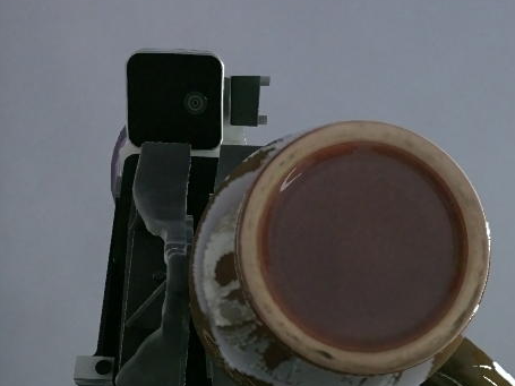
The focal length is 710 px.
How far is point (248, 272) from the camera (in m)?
0.114
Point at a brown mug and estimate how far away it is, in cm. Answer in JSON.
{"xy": [351, 310], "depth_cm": 11.5}
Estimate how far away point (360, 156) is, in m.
0.118
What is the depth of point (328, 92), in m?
0.683
